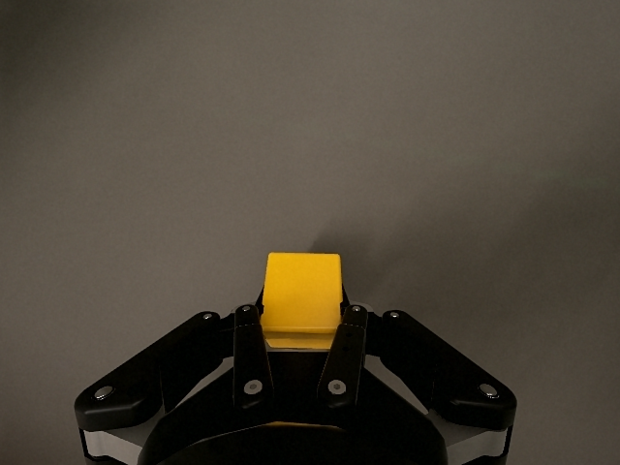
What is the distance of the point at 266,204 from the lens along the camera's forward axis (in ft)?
0.737

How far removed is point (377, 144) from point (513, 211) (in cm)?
14.1

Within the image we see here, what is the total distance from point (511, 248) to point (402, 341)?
0.592ft

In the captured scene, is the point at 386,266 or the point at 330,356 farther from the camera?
the point at 386,266

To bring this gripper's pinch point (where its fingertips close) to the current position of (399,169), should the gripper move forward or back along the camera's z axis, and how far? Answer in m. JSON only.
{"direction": "forward", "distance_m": 0.049}

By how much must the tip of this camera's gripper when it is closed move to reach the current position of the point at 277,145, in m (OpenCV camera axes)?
(-0.026, -0.126, 0.049)

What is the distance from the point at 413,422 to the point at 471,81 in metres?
0.275

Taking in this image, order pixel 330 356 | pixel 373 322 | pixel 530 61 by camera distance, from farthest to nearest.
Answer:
1. pixel 530 61
2. pixel 373 322
3. pixel 330 356

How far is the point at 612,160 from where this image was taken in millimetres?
222

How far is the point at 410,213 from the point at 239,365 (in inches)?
7.67

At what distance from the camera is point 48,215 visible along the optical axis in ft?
0.742

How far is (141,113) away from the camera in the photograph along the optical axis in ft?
0.738

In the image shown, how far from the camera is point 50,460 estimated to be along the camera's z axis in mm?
227

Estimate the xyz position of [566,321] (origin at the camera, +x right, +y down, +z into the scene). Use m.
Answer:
(0.238, 0.082, 0.223)

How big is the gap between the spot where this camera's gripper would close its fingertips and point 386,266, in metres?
0.091

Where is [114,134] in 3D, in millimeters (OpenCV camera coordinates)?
(-183, -92, 225)

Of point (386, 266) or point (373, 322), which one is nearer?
point (373, 322)

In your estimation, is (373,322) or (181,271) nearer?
(373,322)

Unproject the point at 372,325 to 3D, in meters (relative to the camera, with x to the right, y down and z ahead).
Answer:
(0.032, 0.047, 0.122)

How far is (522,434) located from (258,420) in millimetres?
295

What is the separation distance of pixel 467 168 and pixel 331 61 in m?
0.160

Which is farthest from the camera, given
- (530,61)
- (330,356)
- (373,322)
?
(530,61)

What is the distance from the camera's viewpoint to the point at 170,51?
0.225 m

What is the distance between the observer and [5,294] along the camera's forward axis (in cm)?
22.7

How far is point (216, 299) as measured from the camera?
22.5 centimetres

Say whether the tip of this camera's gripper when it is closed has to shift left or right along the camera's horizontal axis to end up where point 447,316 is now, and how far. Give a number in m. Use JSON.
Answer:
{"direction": "right", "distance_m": 0.132}

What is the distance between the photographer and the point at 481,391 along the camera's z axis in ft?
0.248
